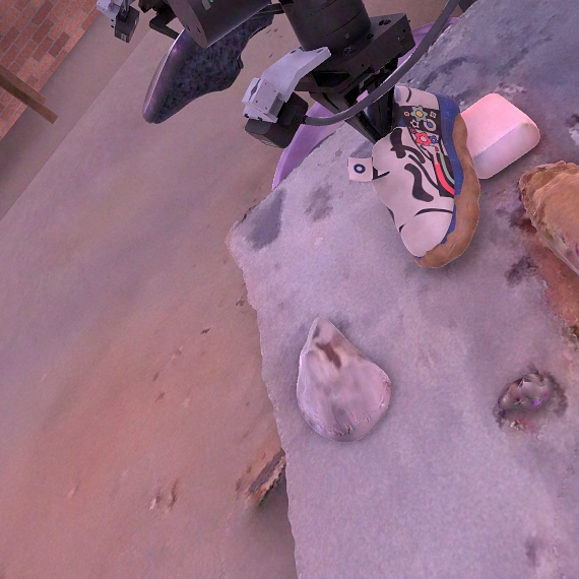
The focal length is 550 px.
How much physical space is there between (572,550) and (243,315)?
0.906 m

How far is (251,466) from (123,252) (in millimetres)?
1045

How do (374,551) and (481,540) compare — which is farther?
(374,551)

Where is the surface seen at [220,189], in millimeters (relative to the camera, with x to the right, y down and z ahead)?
(-194, -284, 1542)

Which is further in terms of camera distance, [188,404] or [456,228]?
[188,404]

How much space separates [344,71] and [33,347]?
1774 mm

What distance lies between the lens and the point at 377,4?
147.6cm

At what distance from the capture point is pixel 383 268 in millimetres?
533

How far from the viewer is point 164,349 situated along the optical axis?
1.320m

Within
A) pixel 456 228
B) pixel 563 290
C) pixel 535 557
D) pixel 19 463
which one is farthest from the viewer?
pixel 19 463

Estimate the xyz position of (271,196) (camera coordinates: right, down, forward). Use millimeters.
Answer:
(-24, -126, 737)

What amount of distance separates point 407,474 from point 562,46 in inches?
16.65

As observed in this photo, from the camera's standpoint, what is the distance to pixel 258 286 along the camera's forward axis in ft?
2.151

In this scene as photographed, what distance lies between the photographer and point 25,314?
2.101 meters

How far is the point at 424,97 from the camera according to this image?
1.615 feet

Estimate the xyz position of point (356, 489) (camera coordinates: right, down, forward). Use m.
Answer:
(0.053, 0.159, 0.435)

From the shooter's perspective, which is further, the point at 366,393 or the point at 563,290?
the point at 366,393

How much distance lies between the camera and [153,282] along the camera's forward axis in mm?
1529

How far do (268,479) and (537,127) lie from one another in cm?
67.8

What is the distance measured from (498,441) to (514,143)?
254mm

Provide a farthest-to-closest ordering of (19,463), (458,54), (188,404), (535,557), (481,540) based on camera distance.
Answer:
1. (19,463)
2. (188,404)
3. (458,54)
4. (481,540)
5. (535,557)

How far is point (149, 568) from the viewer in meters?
0.990

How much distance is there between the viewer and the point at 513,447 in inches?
14.54
